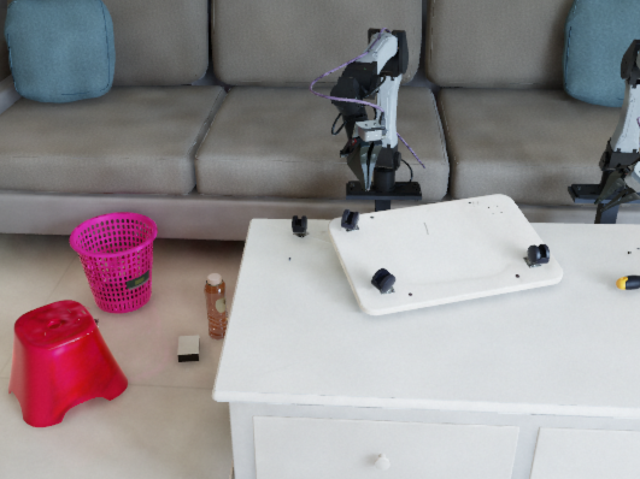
Report the point-to-point distance between the white board at pixel (436, 234) and the point at (509, 261). Round it. Don't use digits. eighteen centimetres
How far back from the lens is the red plastic stool at pixel (68, 337)? Round it. Don't use digits. one hundred eighty-nine centimetres
camera-to-point at (392, 172) minus camera-to-point at (315, 281)? Round it. Don't use digits. thirty-two centimetres
What depth would a depth sensor at the camera report for the white board at pixel (436, 234)? Round it. Don't use digits. one hundred seventy-nine centimetres
Estimate the distance from the camera to the waste basket at pixel (135, 290). Round it. Don't use digits. two hundred thirty-eight centimetres
what depth is the point at (83, 13) at
Round it. Don't use digits. two hundred sixty-six centimetres
